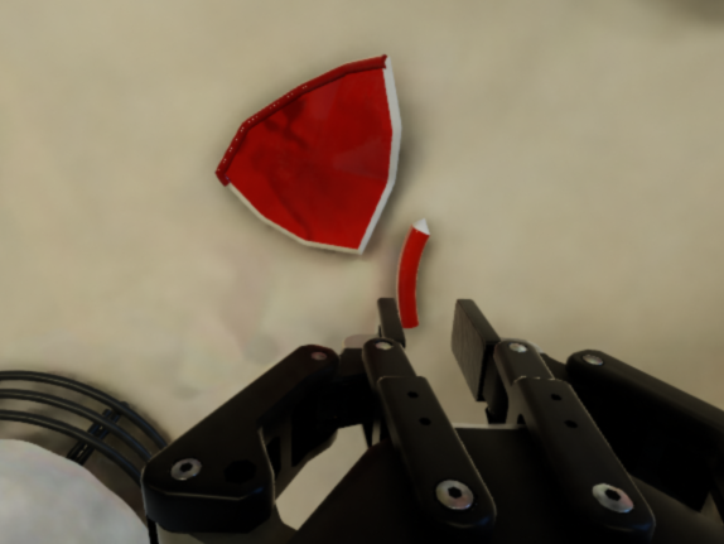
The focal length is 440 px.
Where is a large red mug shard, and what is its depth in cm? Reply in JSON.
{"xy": [328, 188], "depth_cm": 20.4}
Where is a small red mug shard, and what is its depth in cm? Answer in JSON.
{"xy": [402, 283], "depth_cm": 21.0}
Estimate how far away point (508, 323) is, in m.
0.232
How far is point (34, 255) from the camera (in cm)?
22.3
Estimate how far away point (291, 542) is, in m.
0.068
